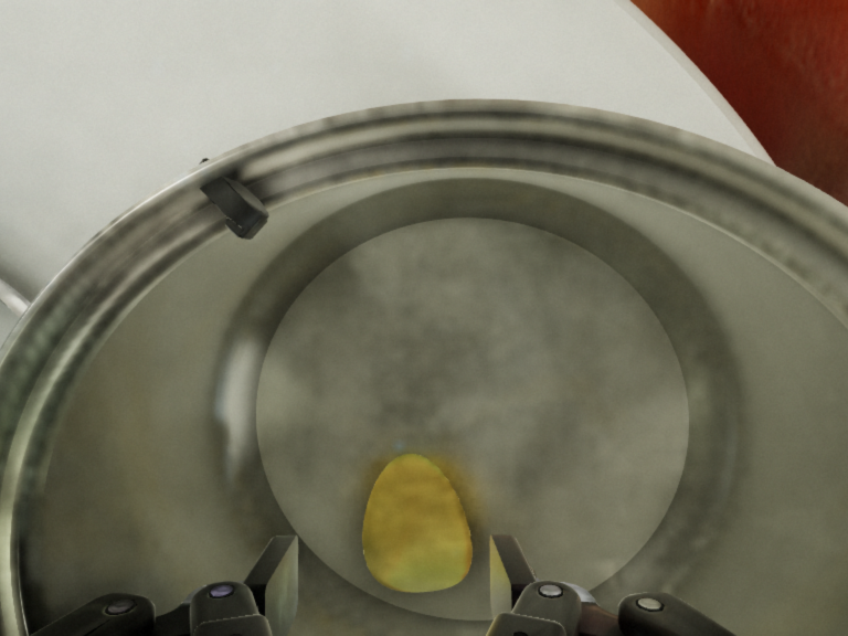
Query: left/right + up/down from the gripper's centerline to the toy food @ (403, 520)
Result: 2 millimeters right and 7 millimeters up.
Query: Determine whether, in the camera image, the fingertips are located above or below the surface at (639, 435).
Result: Below.
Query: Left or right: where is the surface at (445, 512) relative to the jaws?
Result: Right.
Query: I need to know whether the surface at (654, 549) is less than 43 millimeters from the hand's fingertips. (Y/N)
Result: N.
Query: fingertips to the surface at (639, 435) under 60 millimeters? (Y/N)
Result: N.
